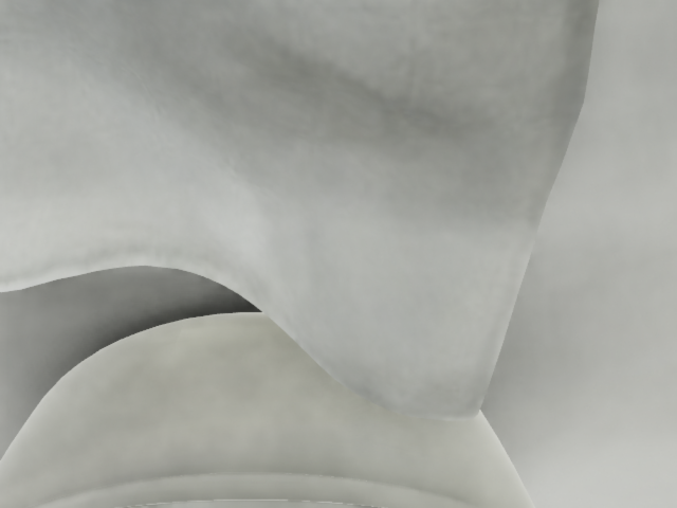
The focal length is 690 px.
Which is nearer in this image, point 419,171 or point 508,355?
point 419,171

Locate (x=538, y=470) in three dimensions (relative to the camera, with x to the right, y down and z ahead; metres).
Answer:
(0.059, 0.064, 0.202)

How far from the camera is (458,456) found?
124 mm

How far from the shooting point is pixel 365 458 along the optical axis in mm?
112

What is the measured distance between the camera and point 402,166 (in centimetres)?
8.1

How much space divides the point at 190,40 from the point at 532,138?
40mm

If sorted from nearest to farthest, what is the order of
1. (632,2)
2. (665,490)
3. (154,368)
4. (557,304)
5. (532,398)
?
(632,2) → (154,368) → (557,304) → (532,398) → (665,490)

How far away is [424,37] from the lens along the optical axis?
6.8 centimetres

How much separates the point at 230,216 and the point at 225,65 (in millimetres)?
26

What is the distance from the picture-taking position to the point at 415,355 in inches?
3.46

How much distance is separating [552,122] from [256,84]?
1.30 inches

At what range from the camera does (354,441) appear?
0.376 ft

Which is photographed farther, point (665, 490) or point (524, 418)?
point (665, 490)

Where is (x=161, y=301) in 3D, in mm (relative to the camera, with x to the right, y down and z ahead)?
(-38, 10, 149)

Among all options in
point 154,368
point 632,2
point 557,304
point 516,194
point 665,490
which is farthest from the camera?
point 665,490

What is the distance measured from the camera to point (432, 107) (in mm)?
72

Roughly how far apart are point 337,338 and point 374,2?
4.4cm

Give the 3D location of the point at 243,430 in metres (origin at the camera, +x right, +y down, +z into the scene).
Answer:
(-0.016, 0.029, 0.113)

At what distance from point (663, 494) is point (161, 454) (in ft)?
0.567

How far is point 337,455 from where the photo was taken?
0.111 meters

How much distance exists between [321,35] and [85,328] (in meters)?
0.108

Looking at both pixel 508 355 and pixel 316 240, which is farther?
pixel 508 355

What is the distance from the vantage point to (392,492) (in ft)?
0.348
